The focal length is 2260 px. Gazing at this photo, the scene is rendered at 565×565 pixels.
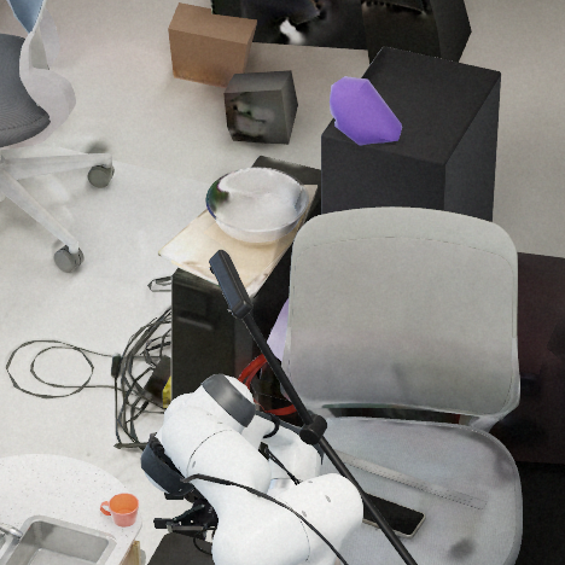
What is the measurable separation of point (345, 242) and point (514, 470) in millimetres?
574

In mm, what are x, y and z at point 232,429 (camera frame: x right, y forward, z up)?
(-80, 3590, -233)

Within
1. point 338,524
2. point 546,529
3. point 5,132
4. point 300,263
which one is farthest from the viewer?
point 5,132

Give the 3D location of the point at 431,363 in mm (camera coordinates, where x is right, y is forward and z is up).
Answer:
(297, 4521, -163)

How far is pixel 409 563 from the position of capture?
152.60 inches

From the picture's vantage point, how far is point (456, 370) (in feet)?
14.80

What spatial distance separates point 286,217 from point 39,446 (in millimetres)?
813

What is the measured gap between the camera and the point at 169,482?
367.8 cm

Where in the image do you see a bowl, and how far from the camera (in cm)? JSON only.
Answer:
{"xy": [261, 205], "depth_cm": 500.6}

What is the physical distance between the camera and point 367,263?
175.13 inches

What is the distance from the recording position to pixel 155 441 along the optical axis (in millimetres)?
3670

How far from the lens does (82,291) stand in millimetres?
5658

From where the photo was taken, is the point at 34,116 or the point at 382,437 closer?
the point at 382,437

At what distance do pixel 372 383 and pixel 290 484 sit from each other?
599mm

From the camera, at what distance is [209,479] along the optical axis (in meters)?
3.50

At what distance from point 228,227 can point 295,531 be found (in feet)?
5.11

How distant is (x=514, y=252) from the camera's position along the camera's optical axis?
14.384ft

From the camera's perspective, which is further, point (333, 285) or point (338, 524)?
point (333, 285)

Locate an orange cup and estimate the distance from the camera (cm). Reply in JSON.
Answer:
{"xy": [123, 510], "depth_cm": 426.0}
